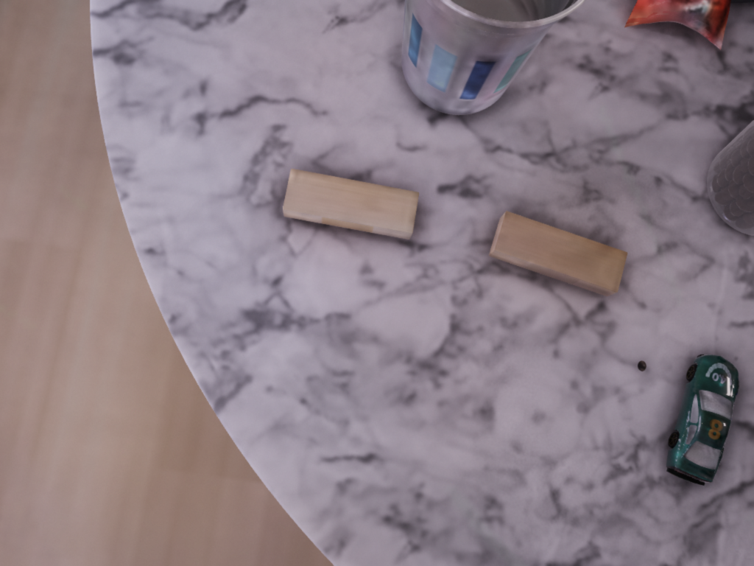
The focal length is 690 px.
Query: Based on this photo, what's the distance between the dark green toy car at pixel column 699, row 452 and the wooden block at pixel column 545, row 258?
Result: Roughly 13.6 cm
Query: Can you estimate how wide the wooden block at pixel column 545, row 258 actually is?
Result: Roughly 2.8 cm
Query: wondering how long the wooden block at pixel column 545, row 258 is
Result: Roughly 7.7 cm
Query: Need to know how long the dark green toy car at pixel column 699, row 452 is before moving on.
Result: Roughly 7.4 cm
